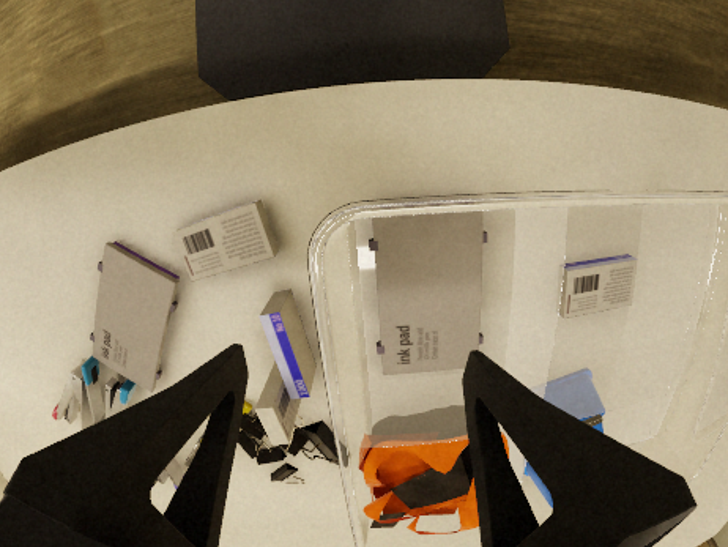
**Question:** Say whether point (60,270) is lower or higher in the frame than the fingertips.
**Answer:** higher

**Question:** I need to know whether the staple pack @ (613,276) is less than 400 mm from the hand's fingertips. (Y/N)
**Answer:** Y

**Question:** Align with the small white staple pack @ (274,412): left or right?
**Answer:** left

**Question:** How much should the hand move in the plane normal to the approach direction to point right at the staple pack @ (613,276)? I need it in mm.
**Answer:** right: 150 / down: 14

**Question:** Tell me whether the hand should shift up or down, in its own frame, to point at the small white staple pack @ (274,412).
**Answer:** down

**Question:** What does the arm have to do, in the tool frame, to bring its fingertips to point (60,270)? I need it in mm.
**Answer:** left: 218 / down: 26 / forward: 93

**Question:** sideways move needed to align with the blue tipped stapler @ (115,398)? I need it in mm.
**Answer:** left: 178

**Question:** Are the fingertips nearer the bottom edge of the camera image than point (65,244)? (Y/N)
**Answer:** Y

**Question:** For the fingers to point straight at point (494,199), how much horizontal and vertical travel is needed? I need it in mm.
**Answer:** right: 48 / up: 42

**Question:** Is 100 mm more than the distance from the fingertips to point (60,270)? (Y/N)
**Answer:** N

